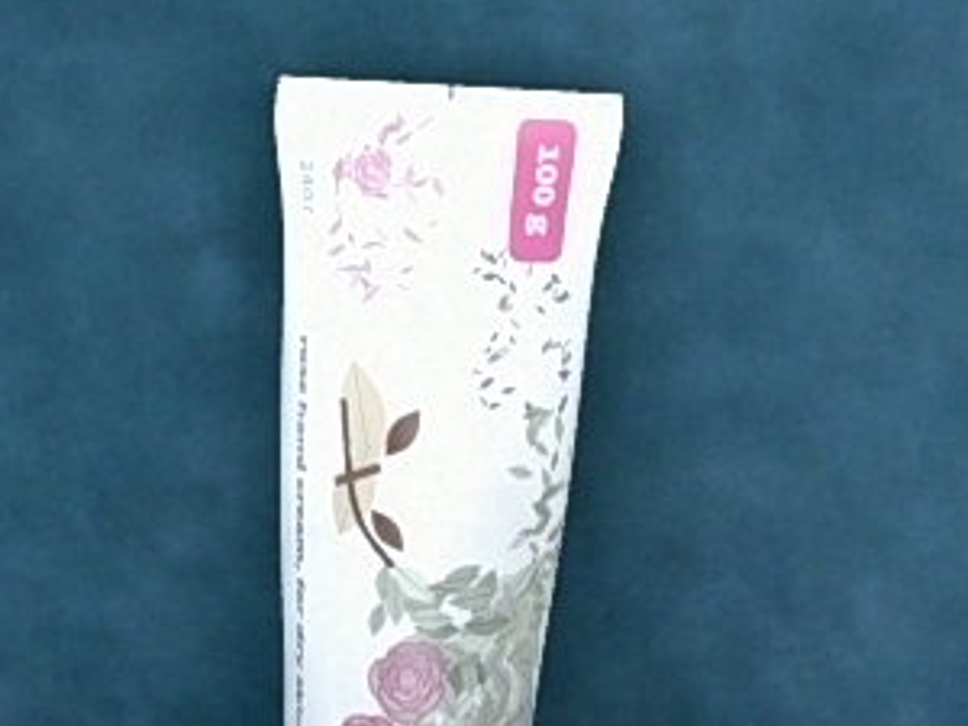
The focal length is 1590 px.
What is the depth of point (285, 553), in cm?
24.3
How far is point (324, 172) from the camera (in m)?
0.241
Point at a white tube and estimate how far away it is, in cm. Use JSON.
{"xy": [385, 221], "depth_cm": 23.9}
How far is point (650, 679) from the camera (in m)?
0.267
